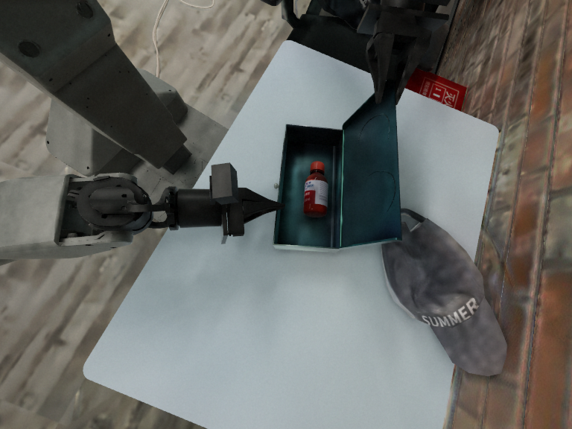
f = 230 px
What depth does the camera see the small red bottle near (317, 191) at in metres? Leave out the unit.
0.427
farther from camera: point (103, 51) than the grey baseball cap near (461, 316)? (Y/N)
Y.
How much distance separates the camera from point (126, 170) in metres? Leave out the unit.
1.060
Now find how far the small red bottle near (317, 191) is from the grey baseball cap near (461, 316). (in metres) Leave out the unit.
0.299
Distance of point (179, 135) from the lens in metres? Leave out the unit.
0.940
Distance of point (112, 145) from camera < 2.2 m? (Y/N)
Y.
